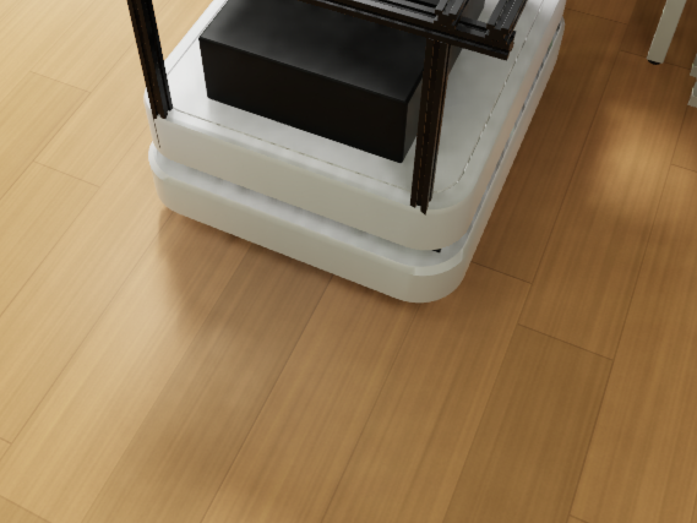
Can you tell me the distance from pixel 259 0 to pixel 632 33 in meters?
1.124

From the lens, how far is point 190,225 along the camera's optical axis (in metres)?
1.992

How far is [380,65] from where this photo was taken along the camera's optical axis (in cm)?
155.8

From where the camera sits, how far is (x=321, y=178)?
5.368 ft

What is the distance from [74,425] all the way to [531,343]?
88.3cm

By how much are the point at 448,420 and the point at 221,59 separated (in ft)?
2.561

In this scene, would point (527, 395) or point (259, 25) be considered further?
point (527, 395)

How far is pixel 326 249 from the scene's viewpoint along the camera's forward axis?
5.821 ft

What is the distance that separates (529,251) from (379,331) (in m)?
0.371

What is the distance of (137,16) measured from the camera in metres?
1.502

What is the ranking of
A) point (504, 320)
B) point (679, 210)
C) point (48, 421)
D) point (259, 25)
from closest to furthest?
point (259, 25) < point (48, 421) < point (504, 320) < point (679, 210)

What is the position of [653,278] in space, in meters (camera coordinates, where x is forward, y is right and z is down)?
(1.937, 0.614, 0.030)

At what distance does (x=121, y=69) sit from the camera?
225.6 centimetres

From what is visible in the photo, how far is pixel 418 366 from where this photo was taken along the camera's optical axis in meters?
1.819

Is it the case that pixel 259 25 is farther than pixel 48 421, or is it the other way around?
pixel 48 421

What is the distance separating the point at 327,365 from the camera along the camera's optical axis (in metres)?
1.816

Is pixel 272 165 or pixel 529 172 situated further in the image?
pixel 529 172

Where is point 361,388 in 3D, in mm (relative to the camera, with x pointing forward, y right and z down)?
(1791, 23, 237)

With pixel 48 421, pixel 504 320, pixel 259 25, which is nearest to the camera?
pixel 259 25

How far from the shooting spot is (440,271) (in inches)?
67.97

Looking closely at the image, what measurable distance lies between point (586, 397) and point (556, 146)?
61.4cm

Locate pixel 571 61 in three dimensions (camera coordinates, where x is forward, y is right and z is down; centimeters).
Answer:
(228.1, 55.0, -49.4)

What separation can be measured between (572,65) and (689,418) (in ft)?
2.996
